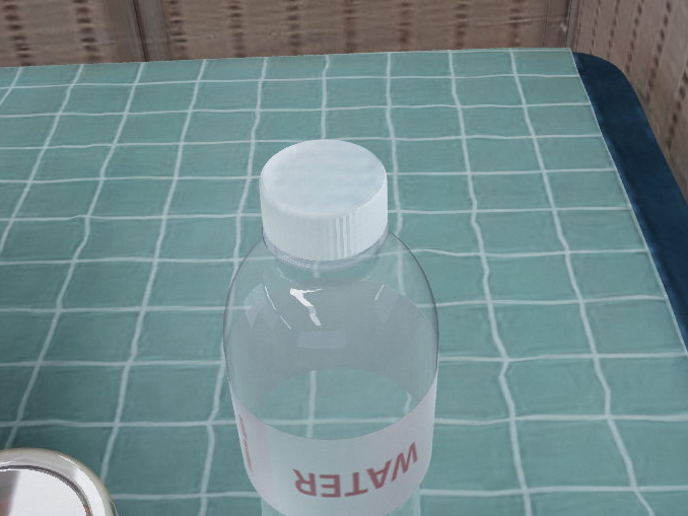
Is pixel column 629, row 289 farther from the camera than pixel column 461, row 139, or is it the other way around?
Pixel column 461, row 139 lies farther out.
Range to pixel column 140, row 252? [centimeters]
Roughly 49.5 centimeters from the viewpoint.
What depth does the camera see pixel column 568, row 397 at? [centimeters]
About 40.9 centimeters from the camera.
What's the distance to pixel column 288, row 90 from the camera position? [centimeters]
61.6 centimeters or so.
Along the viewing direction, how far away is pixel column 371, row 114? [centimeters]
I'd say 59.1 centimeters.
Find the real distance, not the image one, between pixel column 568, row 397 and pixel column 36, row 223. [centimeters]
Roughly 33.0 centimeters in a straight line.
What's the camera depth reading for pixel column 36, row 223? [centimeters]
51.6 centimeters.
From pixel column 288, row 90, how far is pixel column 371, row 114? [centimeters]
It's about 6.9 centimeters.
